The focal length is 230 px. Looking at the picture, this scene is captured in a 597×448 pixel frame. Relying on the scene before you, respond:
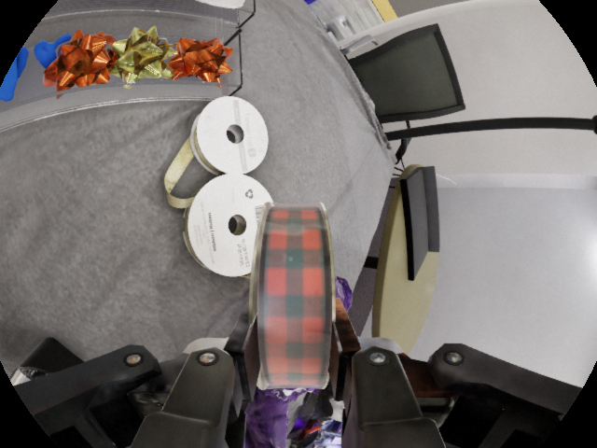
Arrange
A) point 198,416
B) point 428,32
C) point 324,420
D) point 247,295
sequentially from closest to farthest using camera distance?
1. point 198,416
2. point 247,295
3. point 324,420
4. point 428,32

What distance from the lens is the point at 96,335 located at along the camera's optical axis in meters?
0.125

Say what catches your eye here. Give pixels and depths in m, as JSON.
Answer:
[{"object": "black panel", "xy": [416, 187], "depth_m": 0.687}, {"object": "plaid ribbon spool", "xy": [298, 328], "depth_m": 0.068}, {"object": "red bow", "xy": [104, 62], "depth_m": 0.096}, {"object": "white ribbon spool", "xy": [220, 110], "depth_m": 0.190}, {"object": "chair", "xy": [400, 81], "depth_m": 0.857}, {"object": "gold bow", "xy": [144, 53], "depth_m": 0.121}]

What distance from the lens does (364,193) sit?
425 millimetres

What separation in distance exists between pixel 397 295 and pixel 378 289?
13.9cm

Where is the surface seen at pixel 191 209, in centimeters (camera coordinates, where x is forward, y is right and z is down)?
(18.0, -9.2, -1.2)

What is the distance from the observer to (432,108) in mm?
875

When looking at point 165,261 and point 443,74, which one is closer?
point 165,261

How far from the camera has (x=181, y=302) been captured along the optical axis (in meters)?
0.190

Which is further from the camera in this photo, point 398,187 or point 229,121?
point 398,187

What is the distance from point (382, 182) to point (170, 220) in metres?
0.445

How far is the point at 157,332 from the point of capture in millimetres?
170

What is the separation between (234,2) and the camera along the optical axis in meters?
0.127

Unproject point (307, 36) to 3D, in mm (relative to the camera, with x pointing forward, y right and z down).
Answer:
(300, 15, -326)

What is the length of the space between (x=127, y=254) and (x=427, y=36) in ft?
3.936

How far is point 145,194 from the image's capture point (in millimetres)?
165

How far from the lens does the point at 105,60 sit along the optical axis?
96mm

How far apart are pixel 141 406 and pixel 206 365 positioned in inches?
0.91
